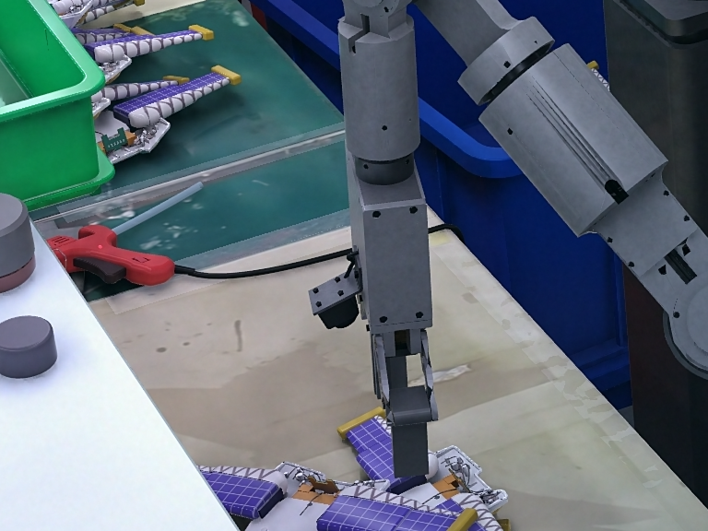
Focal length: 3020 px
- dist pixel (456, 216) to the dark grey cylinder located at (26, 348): 1.40 m
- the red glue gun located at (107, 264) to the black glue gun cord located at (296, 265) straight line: 0.16 m
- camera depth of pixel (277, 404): 2.45 m
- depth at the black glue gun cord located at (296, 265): 2.62 m
